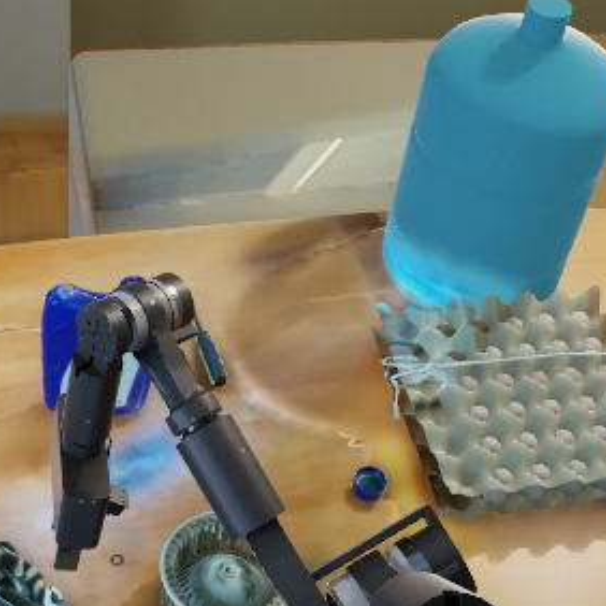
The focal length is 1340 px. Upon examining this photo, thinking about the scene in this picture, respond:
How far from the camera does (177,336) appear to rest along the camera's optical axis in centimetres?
125.2

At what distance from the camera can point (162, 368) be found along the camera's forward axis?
122.7cm

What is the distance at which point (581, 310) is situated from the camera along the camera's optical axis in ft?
5.993

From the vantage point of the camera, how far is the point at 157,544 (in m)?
1.543

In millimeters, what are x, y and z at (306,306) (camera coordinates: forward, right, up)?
(1846, 4, -5)

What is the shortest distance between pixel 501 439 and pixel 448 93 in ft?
1.390

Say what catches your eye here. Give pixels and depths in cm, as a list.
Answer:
- large blue water jug [514, 200]: 168.9 cm
- grey egg trays [544, 409]: 166.1 cm

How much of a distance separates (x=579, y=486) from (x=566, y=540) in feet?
0.218

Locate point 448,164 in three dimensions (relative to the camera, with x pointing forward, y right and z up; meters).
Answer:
(1.690, 0.179, 0.171)

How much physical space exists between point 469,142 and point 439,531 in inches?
23.66

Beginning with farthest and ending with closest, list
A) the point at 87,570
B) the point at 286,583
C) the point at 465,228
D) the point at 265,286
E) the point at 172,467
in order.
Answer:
1. the point at 265,286
2. the point at 465,228
3. the point at 172,467
4. the point at 87,570
5. the point at 286,583

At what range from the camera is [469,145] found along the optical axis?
1.651m

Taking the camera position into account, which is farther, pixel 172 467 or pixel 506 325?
pixel 506 325

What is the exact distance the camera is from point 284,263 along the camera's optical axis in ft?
6.233

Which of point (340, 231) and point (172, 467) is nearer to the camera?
point (172, 467)

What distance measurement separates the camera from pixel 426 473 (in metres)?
1.641

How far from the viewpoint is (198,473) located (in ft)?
3.947

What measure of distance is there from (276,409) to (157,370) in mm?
494
